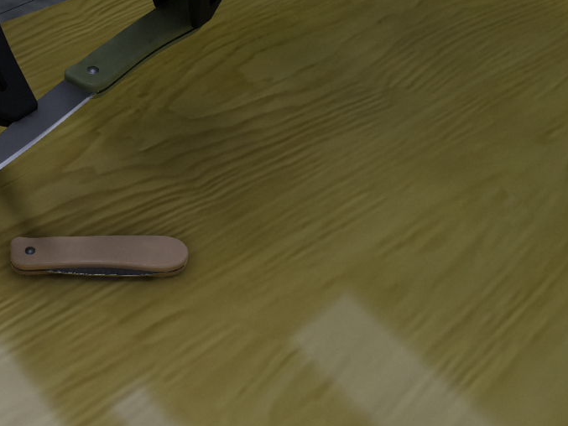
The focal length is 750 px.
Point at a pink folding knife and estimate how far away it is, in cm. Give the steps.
Pixel: (102, 251)
Edges: (11, 256), (187, 256)
Apparent size = 187 - 11 = 176 px
Actual size ≈ 9.9 cm
Depth = focal length * actual size / apparent size = 750 * 9.9 / 176 = 42.2 cm
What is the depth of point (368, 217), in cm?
48.6
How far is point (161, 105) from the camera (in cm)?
54.1
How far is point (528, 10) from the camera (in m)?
0.701
